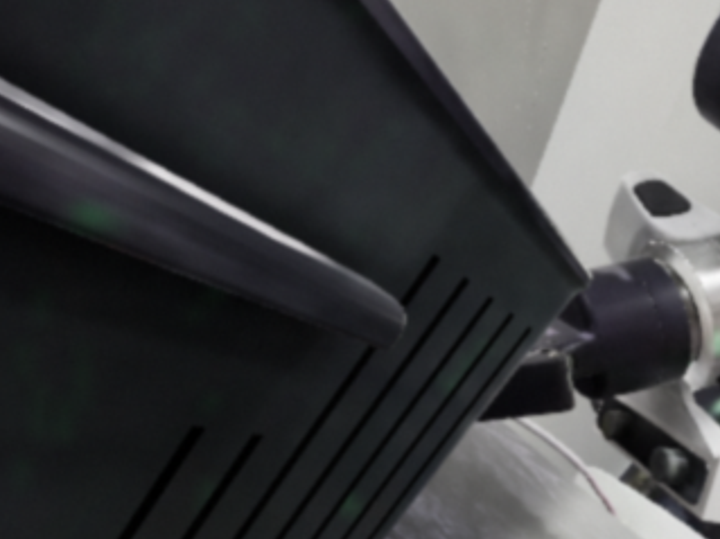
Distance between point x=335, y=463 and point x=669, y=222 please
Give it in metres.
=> 0.341
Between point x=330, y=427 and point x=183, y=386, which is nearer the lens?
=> point x=183, y=386
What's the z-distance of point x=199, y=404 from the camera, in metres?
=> 0.063
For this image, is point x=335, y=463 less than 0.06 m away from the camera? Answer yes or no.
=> no
